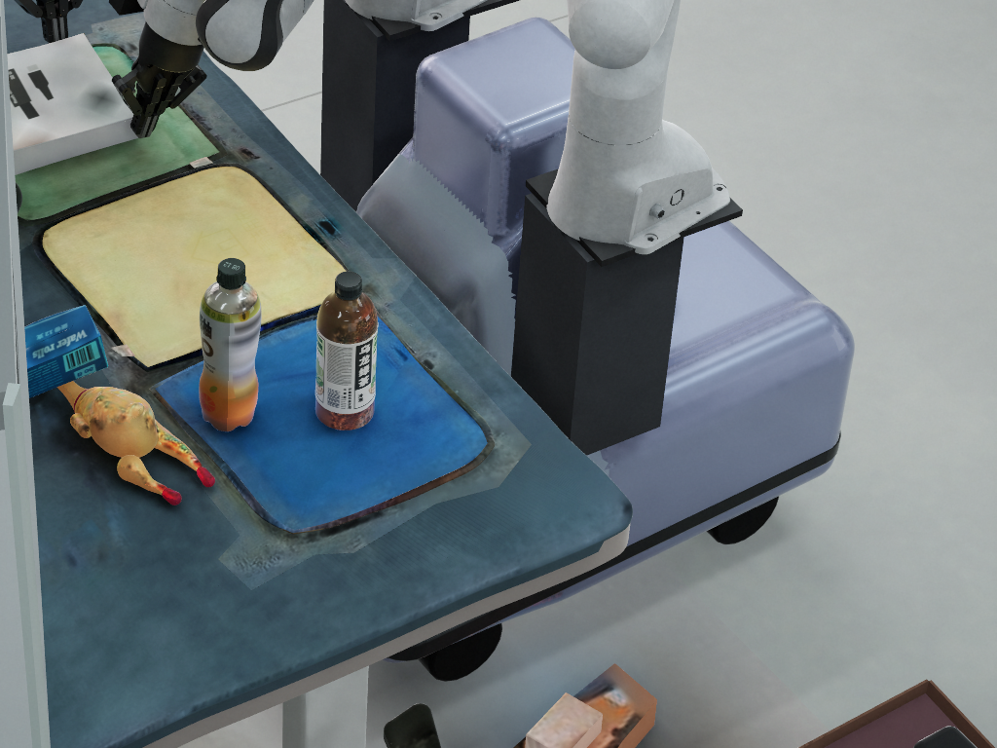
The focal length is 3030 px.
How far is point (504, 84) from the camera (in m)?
3.769
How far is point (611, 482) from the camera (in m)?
3.302
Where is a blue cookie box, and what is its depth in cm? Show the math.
Location: (47, 341)
Endpoints: (45, 317), (71, 381)
Apparent span = √((71 - 45)² + (381 - 317)²) = 69 px
Real span ≈ 7.5 cm
Distance = focal length × real span / apparent span = 3030 × 7.5 / 69 = 329.3 cm
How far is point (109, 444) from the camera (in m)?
3.254
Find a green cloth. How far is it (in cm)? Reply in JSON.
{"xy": [49, 203], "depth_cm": 359.4}
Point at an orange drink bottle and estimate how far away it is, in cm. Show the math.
Location: (230, 374)
Endpoints: (203, 356), (254, 356)
Apparent span = 254 - 203 = 51 px
Real span ≈ 5.5 cm
Distance = focal length × real span / apparent span = 3030 × 5.5 / 51 = 326.8 cm
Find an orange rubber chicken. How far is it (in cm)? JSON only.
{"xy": [113, 431], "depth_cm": 324.7}
